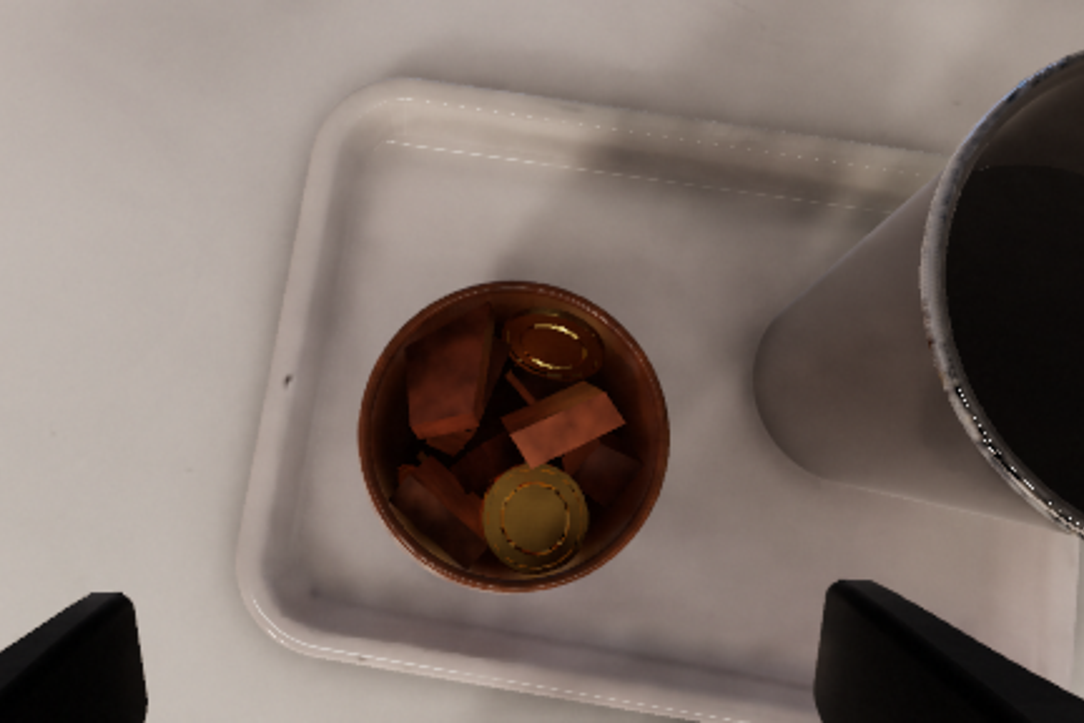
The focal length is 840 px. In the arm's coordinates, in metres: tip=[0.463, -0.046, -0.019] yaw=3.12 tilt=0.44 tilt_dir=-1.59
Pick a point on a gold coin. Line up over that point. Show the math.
Gold coin: at (520, 513)
Going straight down, the gripper lands at: (476, 588)
Offset right in the image ≈ 0.010 m
Offset up in the image ≈ 0.016 m
Image right, in the arm's axes = (cos(yaw), sin(yaw)) = (cos(3.12), sin(3.12)) = (-1.000, 0.022)
Image up, in the arm's axes = (-sin(yaw), cos(yaw)) = (-0.022, -1.000)
Move = offset right × image right + offset up × image up = 0.010 × (-1.000, 0.022) + 0.016 × (-0.022, -1.000) = (-0.010, -0.016) m
Goal = tip + move = (0.463, -0.046) + (-0.010, -0.016) = (0.453, -0.062) m
Distance to move = √((-0.010)² + (-0.016)²) = 0.019 m
Lined up before the move (within 0.02 m)? 0.019 < 0.02, so yes
